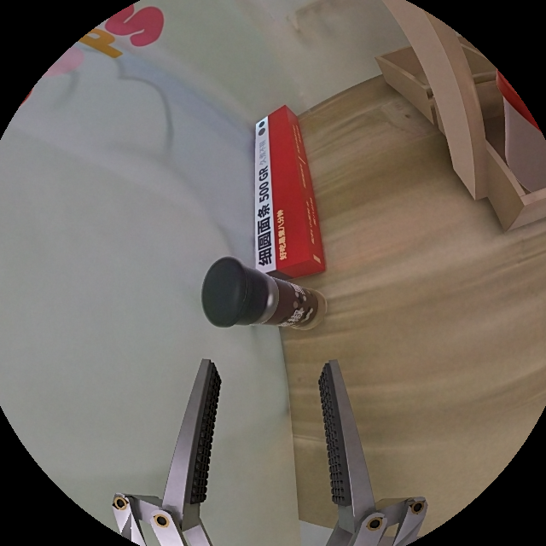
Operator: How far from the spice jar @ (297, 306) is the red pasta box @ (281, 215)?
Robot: 10 cm
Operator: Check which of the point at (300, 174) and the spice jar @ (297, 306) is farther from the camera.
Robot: the point at (300, 174)
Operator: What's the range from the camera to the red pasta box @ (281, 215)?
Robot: 21 cm
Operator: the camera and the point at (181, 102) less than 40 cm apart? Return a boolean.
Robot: true
